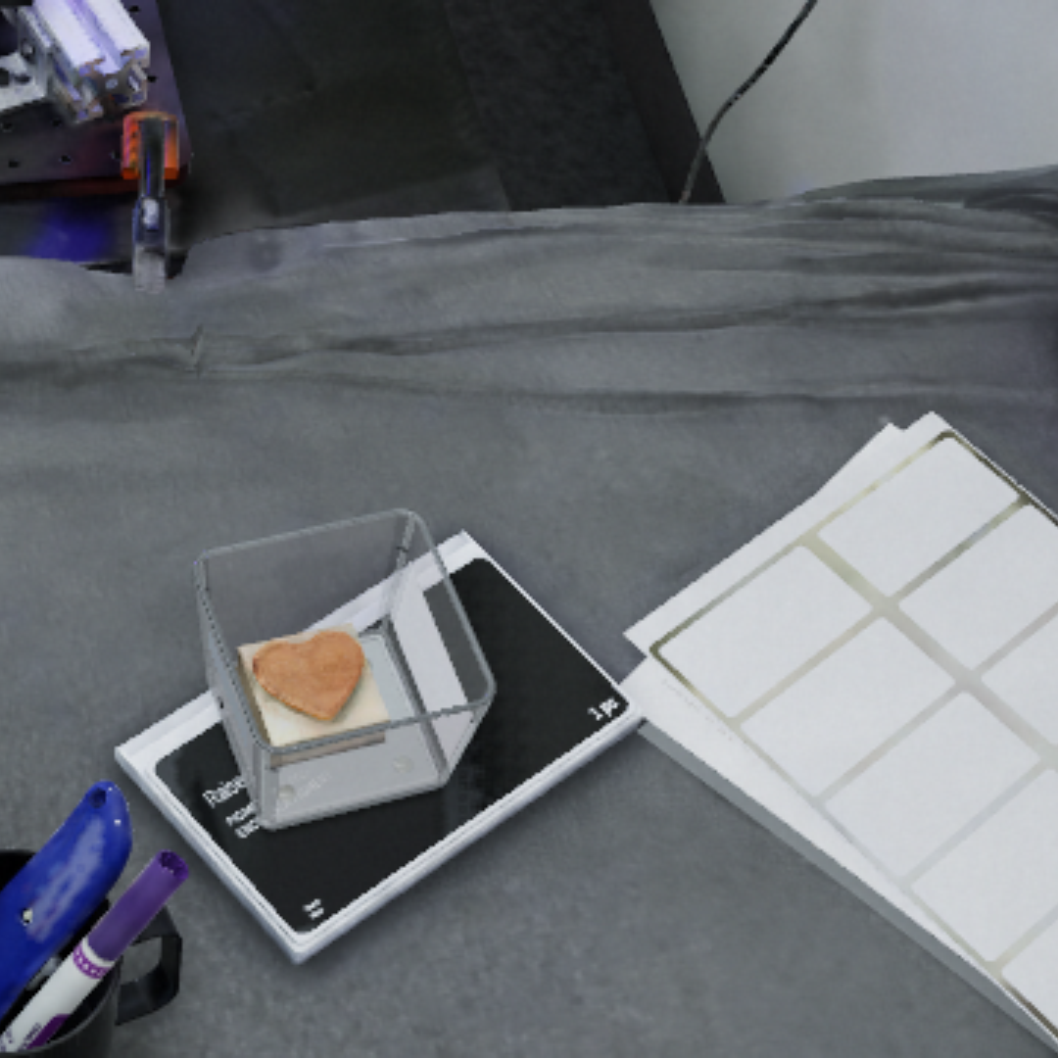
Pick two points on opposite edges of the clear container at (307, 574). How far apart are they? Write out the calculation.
Real size ≈ 11.7 cm
Edge pixels: (312, 526), (381, 802)
Apparent size = √((381 − 312)² + (802 − 526)²) = 284 px
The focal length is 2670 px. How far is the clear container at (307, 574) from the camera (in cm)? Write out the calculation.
Depth = focal length × real size ÷ apparent size = 2670 × 11.7 ÷ 284 = 110.0 cm
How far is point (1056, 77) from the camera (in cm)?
165.7
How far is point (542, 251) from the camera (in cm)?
132.1
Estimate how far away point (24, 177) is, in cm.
130.0
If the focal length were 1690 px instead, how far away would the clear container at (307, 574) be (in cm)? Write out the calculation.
Depth = focal length × real size ÷ apparent size = 1690 × 11.7 ÷ 284 = 69.6 cm
